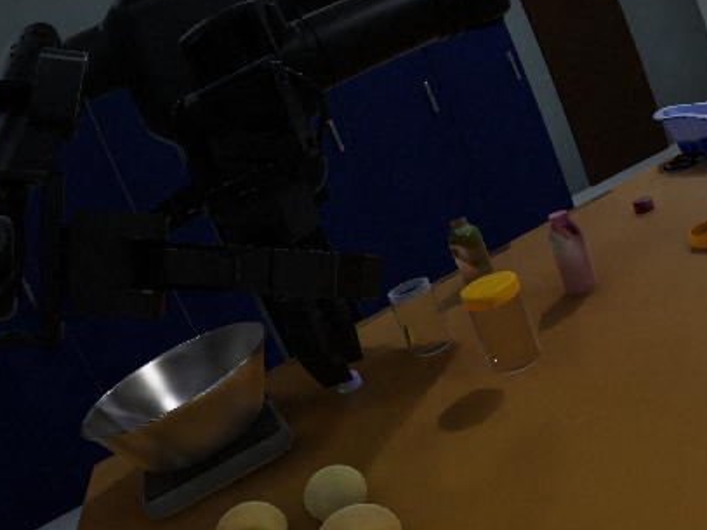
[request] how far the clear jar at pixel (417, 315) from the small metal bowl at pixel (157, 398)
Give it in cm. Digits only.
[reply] 27.7
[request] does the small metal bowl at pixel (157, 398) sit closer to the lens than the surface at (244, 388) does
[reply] no
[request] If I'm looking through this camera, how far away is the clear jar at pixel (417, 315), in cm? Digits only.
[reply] 52.9
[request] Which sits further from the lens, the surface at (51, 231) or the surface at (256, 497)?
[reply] surface at (256, 497)
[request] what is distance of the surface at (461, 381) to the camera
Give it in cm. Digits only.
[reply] 46.5
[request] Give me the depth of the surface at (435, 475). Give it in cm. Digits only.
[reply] 35.9
